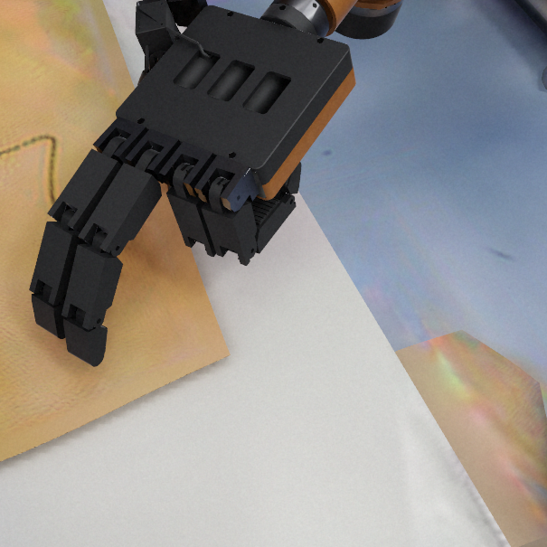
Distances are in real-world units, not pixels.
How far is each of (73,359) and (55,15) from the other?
39.3 centimetres

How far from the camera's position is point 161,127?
1.929 ft

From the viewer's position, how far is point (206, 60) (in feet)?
2.052

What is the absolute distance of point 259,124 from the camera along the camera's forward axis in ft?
1.870

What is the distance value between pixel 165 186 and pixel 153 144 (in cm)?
16.6

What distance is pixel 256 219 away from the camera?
594 mm

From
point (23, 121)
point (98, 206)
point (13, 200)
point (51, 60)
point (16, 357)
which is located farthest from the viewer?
point (51, 60)

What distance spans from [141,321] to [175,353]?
3.9 centimetres

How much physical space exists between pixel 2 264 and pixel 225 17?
25.5 cm

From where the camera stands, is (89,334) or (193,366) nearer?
(89,334)

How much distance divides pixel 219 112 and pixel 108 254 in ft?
0.392

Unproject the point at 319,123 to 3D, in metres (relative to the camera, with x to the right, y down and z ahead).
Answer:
(0.031, -0.102, 0.592)

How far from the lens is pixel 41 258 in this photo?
0.590 meters

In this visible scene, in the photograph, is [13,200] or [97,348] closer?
[97,348]

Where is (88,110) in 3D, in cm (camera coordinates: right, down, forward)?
(-16.7, -14.7, 79.1)

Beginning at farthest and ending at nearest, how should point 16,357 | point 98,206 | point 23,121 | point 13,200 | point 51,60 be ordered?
point 51,60, point 23,121, point 13,200, point 16,357, point 98,206

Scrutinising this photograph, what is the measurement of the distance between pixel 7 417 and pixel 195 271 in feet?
0.602

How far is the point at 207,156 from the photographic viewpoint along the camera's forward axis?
0.562 metres

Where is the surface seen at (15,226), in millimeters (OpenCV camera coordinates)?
(-207, -38, 705)

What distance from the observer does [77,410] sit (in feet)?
2.015

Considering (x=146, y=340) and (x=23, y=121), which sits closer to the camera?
(x=146, y=340)

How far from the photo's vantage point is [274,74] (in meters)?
0.595

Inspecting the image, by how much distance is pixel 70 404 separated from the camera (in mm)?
617
